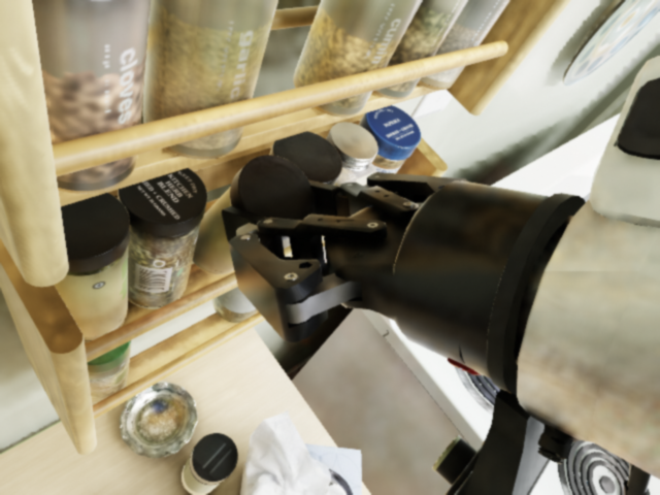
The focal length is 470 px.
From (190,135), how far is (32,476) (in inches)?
21.22

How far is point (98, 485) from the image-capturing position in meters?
0.541

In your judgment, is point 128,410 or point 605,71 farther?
point 605,71

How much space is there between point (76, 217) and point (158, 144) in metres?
0.100

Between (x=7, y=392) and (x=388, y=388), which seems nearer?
(x=7, y=392)

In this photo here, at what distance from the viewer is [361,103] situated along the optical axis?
0.892ft

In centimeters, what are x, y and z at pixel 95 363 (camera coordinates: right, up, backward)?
(-15.9, -7.9, -31.7)

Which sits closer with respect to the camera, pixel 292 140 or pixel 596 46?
pixel 292 140

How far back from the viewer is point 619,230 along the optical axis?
134 mm

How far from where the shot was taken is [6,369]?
399mm

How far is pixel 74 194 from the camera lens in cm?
19.2

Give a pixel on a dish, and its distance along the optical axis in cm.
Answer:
(163, 403), 60.8 cm

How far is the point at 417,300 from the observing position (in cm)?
17.4

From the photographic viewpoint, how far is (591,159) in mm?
910

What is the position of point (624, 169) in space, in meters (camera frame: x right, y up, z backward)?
(0.091, 0.024, -0.144)

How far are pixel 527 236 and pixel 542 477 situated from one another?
2.499 feet

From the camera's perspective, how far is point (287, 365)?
152.6cm

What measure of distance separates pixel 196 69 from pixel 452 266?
120mm

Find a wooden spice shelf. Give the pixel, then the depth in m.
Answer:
(51, 319), 0.222 m
